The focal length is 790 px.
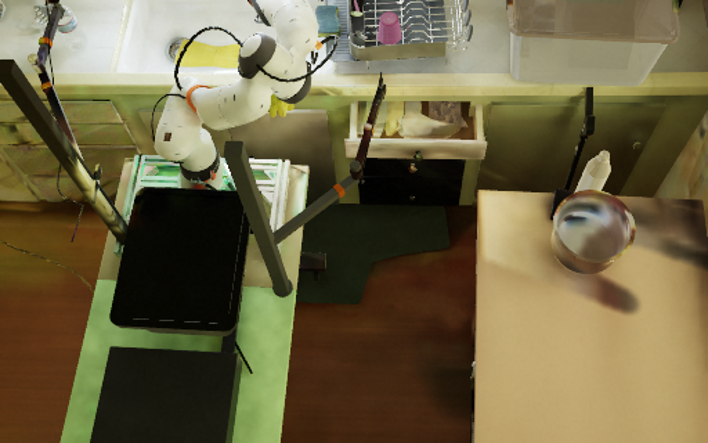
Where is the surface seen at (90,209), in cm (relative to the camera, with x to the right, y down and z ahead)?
(-114.4, -5.1, 342.2)

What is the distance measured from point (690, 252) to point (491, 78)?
2.620 ft

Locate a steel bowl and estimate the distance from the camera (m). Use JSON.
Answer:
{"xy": [589, 242], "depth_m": 2.225}

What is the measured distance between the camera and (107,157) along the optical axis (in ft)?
9.721

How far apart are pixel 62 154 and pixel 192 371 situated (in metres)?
0.671

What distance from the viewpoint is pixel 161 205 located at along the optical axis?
7.368ft

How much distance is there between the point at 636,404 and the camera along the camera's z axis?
2.025m

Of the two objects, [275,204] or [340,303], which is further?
[340,303]

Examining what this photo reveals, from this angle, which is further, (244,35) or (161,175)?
(244,35)

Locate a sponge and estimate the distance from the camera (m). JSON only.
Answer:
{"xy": [325, 11], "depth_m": 2.581}

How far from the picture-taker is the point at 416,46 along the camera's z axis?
8.010 ft

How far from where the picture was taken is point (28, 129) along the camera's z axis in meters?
2.817

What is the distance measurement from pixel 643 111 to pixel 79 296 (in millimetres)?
2282

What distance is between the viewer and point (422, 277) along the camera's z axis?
320.9 centimetres

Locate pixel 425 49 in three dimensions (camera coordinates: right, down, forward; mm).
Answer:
(222, -536, 2454)

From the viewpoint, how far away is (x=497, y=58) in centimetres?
254.7

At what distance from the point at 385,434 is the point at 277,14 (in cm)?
163.7

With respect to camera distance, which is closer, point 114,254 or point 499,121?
point 114,254

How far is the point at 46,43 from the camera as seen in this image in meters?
2.241
